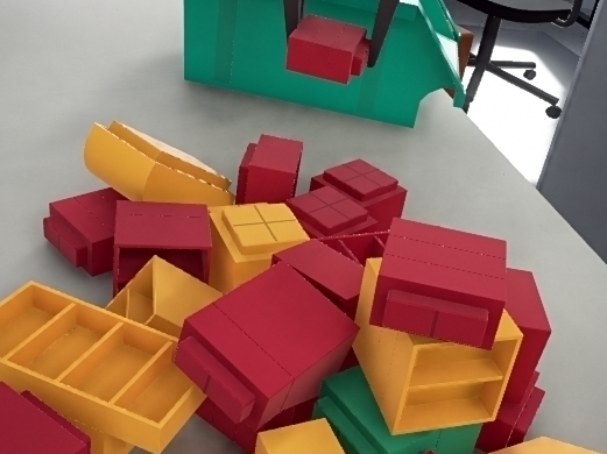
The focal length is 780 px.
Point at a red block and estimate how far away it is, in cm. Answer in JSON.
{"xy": [330, 48], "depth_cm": 34.0}
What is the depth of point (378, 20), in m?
0.344
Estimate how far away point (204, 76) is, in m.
0.459
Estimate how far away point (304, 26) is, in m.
0.354
